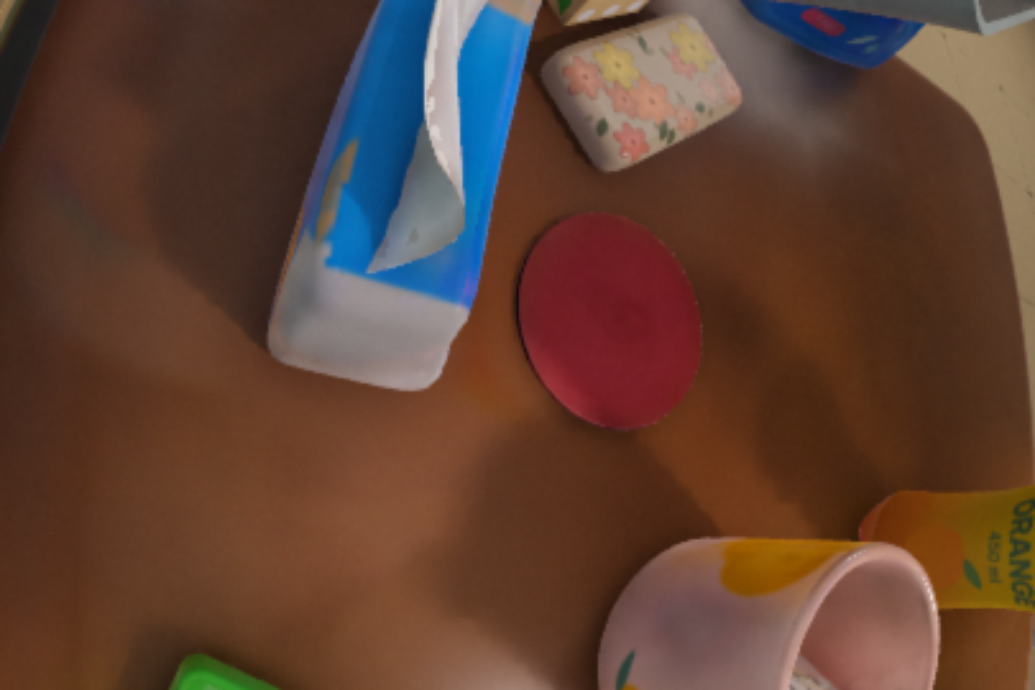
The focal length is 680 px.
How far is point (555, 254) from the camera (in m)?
0.271
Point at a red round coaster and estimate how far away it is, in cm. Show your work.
Position in the image: (576, 313)
Endpoints: (609, 215), (609, 429)
Apparent size = 429 - 215 = 214 px
True size ≈ 9.1 cm
Depth = focal length · true size / apparent size = 680 · 9.1 / 214 = 28.9 cm
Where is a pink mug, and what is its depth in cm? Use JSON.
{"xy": [729, 619], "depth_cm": 19.4}
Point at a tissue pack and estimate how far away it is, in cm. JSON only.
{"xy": [394, 292], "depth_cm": 15.6}
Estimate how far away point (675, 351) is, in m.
0.289
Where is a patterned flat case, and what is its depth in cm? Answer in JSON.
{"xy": [629, 80], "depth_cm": 29.1}
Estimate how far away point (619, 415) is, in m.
0.269
